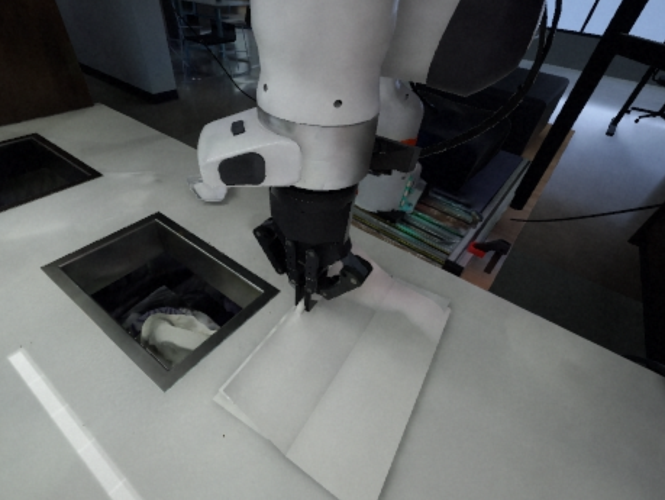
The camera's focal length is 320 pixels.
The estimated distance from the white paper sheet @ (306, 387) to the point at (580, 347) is 379 mm.
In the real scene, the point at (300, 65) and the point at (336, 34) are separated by 25 mm, point to point.
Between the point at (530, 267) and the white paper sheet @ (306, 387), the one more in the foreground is the white paper sheet @ (306, 387).
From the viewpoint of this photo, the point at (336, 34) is 168 mm away.
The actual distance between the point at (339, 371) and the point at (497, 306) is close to 269 mm.
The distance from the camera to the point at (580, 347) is 454 mm.
